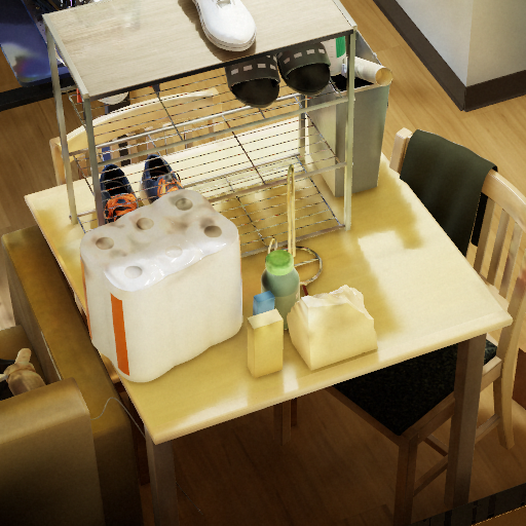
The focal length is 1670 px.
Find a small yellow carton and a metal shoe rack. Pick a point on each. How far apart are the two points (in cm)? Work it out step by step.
Small yellow carton: pixel (265, 362), depth ≈ 373.3 cm
Metal shoe rack: pixel (129, 50), depth ≈ 360.5 cm
Offset in the image plane ≈ 74.0 cm
Depth offset = 373.3 - 360.5 = 12.8 cm
Total distance = √(offset in the image plane² + depth offset²) = √(74.0² + 12.8²) = 75.1 cm
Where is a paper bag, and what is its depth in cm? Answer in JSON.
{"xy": [322, 317], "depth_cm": 366.3}
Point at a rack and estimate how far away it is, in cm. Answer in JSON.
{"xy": [290, 168], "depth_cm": 379.5}
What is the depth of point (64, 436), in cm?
360.5
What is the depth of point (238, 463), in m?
4.541
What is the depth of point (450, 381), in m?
4.139
